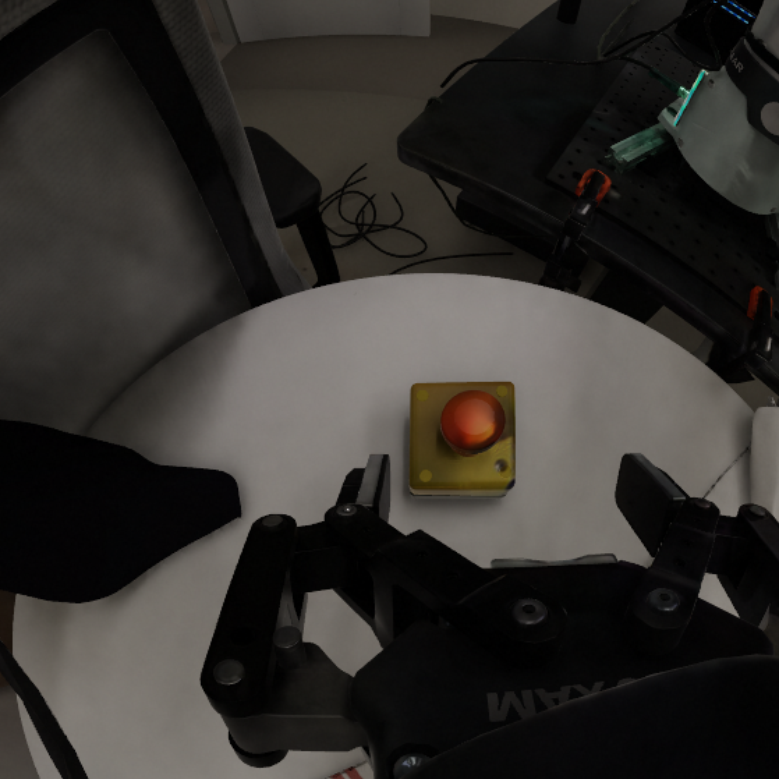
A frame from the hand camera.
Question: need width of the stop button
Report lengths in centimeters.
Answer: Just about 7.0 cm.

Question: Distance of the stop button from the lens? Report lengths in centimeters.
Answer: I'd say 26.3 cm.

